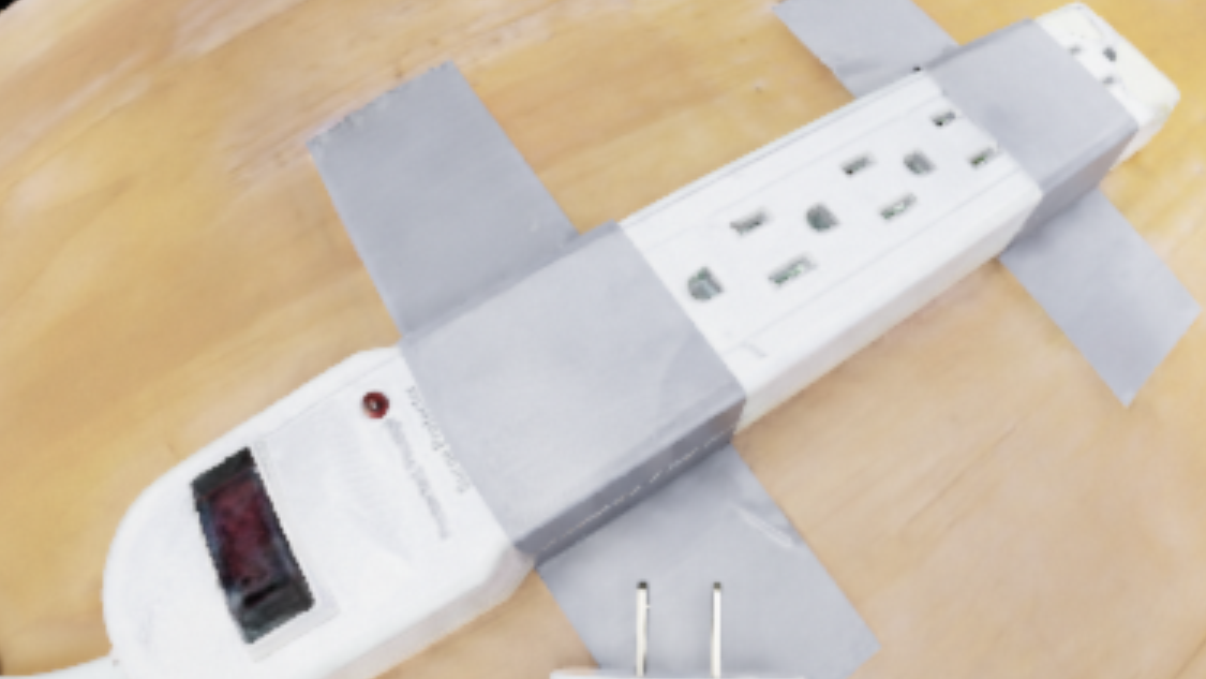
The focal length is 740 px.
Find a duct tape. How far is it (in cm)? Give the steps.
Position in the image: (538, 426)
Opposite edges: (472, 482), (701, 333)
Size in pixels = √((701 - 472)² + (482 - 333)²) = 273 px
Real size ≈ 4.7 cm
Distance from the camera = focal length · real size / size in pixels = 740 · 4.7 / 273 = 12.7 cm
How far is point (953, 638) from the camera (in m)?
0.136
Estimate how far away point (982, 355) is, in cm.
16.2
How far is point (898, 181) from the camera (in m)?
0.147
